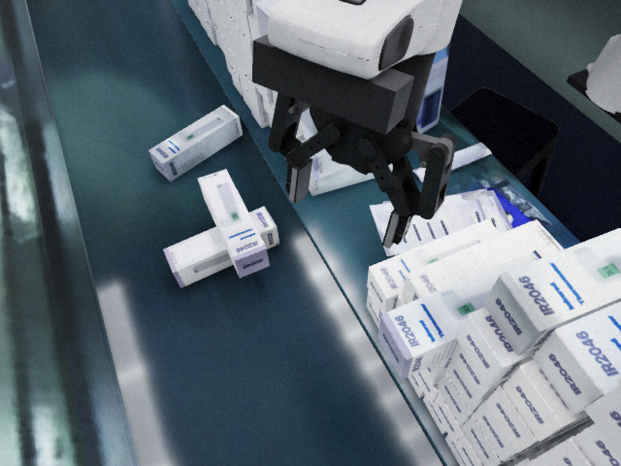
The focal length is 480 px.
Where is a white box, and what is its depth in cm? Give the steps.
Pixel: (217, 202)
Edges: (218, 229), (249, 215)
Apparent span = √((249 - 218)² + (229 - 215)²) = 34 px
True span ≈ 4.9 cm
Depth = focal length · true span / apparent span = 480 · 4.9 / 34 = 69.2 cm
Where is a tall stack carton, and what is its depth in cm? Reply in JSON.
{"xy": [470, 459], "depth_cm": 51.2}
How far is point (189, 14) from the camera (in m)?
1.18
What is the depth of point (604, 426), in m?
0.28
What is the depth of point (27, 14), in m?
1.22
